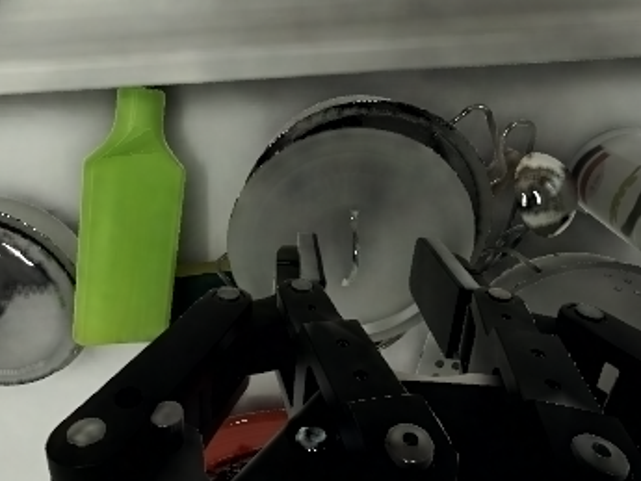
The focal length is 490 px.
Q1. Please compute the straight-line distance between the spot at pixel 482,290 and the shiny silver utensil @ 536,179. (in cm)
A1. 10.2 centimetres.

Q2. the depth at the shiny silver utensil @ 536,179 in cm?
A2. 21.4 centimetres.

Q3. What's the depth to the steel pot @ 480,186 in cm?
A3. 19.6 centimetres.

